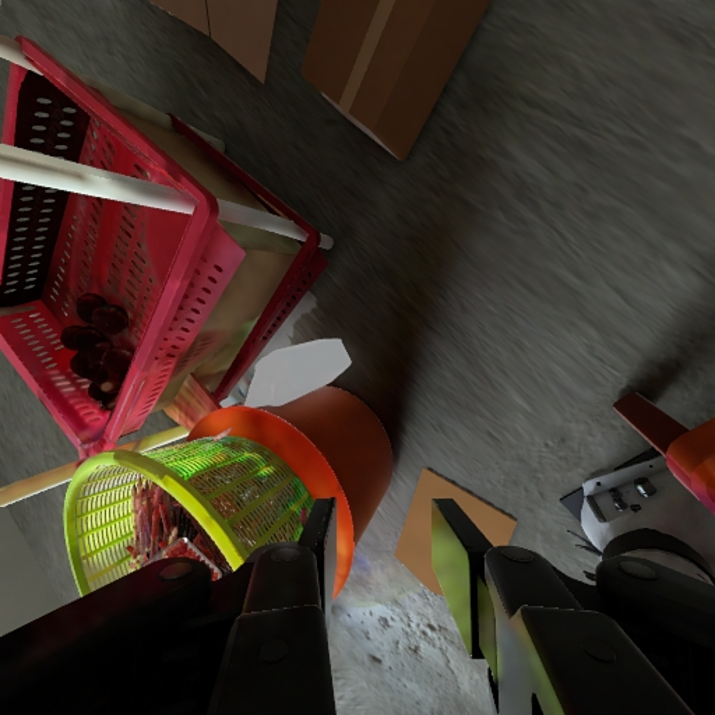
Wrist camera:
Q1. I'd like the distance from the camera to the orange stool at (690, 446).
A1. 342 millimeters

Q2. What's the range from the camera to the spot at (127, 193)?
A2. 342 millimeters

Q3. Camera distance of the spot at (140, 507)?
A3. 532 millimeters

